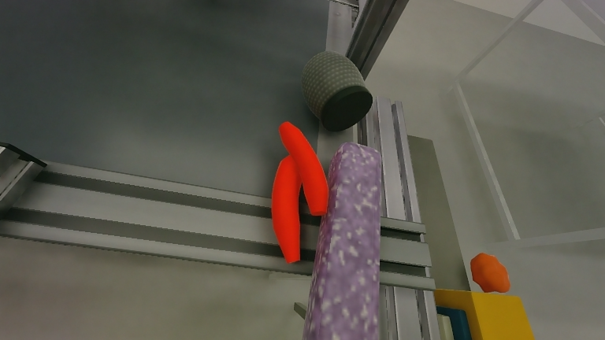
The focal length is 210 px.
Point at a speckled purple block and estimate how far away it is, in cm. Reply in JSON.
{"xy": [347, 223], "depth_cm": 14.9}
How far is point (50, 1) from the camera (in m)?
0.247
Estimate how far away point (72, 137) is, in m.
0.180
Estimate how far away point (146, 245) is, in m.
0.154
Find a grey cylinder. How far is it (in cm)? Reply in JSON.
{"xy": [323, 76], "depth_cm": 19.6}
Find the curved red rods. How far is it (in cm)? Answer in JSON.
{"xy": [288, 189], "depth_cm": 16.9}
